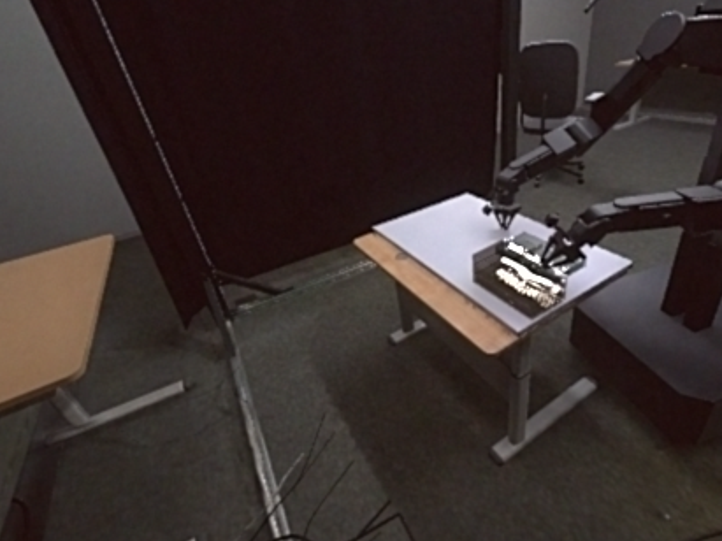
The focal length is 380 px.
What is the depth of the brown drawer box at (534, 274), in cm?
106.0
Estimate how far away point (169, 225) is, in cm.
174.6
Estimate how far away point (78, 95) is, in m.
1.352
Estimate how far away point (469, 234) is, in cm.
144.0
